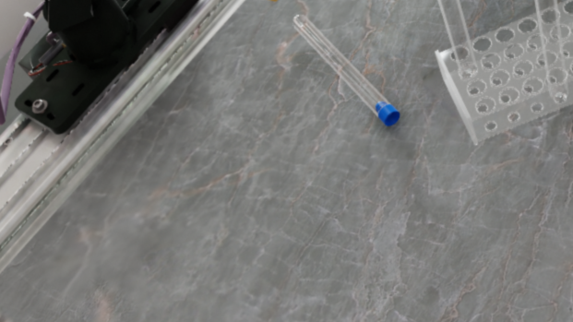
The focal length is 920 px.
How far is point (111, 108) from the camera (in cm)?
86.0
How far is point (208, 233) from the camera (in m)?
0.745
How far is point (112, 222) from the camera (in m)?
0.783
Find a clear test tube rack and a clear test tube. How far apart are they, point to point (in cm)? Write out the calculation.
Clear test tube rack: pixel (469, 103), depth ≈ 69.5 cm
Clear test tube: pixel (449, 5), depth ≈ 64.3 cm
Offset across the image ≈ 7.0 cm
Depth offset = 69.5 - 64.3 = 5.2 cm
Straight-line distance = √(offset across the image² + depth offset²) = √(7.0² + 5.2²) = 8.7 cm
